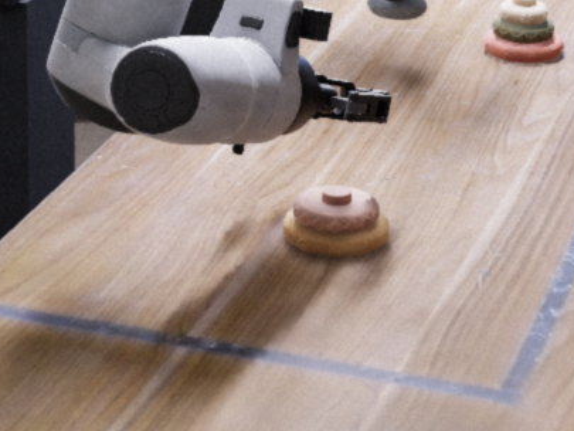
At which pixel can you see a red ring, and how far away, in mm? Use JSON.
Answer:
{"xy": [549, 53], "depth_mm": 2543}

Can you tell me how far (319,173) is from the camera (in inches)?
88.76

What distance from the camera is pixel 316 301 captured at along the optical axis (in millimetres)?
2007

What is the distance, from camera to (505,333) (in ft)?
6.438

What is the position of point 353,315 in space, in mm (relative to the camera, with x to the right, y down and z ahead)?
(55, 83, 1985)

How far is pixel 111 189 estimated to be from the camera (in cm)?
220.6

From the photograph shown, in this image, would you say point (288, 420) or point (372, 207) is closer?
point (288, 420)

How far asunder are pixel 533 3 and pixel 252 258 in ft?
2.007

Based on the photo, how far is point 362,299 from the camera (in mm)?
2012

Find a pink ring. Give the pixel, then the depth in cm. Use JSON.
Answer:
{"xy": [315, 203], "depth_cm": 210.3}

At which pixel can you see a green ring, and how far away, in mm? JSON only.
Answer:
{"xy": [527, 33], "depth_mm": 2538}

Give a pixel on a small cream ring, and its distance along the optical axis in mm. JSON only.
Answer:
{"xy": [518, 7], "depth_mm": 2544}

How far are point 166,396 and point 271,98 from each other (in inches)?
10.64

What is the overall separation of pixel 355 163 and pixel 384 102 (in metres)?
0.201

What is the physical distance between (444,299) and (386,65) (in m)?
0.557

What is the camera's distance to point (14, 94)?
2723 millimetres

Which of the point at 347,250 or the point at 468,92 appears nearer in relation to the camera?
the point at 347,250

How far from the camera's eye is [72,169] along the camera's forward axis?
2.895m

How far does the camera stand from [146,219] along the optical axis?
2.148 metres

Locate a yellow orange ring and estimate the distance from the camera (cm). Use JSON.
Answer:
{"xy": [312, 240], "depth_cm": 208.4}

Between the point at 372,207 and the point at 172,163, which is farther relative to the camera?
the point at 172,163

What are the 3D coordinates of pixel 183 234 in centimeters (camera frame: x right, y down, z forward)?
(-9.1, 1.7, 212.0)

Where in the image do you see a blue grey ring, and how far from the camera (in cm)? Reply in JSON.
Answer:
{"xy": [403, 10], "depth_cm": 247.1}
